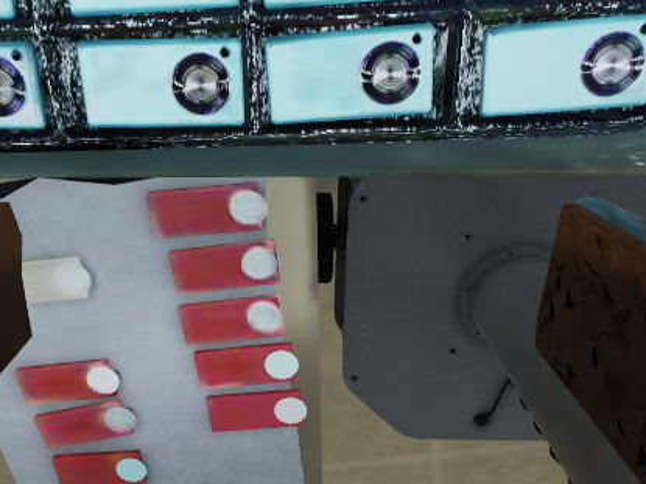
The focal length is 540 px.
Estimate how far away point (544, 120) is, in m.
0.353
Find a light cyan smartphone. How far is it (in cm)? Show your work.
Location: (592, 70)
Edge pixels: (567, 20), (574, 110)
Size in the image = √((574 − 567)² + (110 − 20)²) = 90 px
True size ≈ 5.6 cm
Depth = focal length × true size / size in the image = 540 × 5.6 / 90 = 33.6 cm
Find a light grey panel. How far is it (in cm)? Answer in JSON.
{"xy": [63, 223], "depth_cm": 63.3}
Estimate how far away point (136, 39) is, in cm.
34.4
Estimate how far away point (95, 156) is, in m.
0.453
